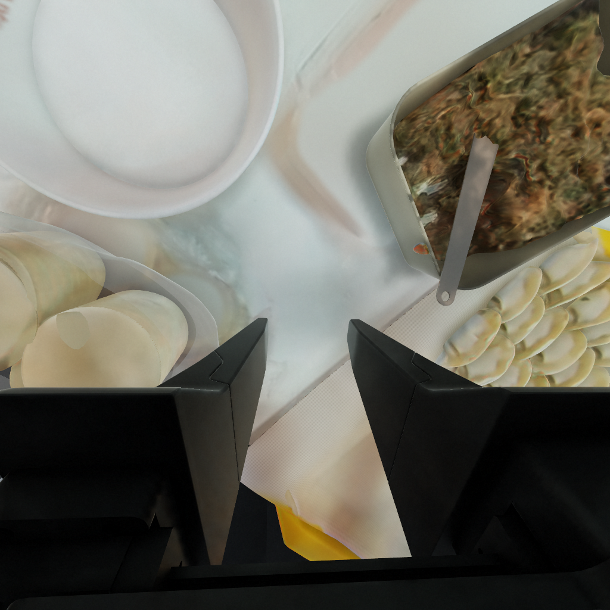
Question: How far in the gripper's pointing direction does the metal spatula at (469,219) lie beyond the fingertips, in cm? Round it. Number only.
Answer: 8

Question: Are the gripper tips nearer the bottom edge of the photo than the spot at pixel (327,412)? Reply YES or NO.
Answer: NO

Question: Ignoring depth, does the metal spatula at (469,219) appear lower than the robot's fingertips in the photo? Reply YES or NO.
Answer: NO

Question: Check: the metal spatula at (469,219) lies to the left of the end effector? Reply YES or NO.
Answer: NO

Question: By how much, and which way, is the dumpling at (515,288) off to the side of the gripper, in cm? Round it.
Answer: 18 right

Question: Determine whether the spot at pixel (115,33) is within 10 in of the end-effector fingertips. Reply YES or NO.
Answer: YES

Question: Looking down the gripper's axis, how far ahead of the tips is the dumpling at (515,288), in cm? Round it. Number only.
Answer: 10

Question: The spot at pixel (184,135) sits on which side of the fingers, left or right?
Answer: left

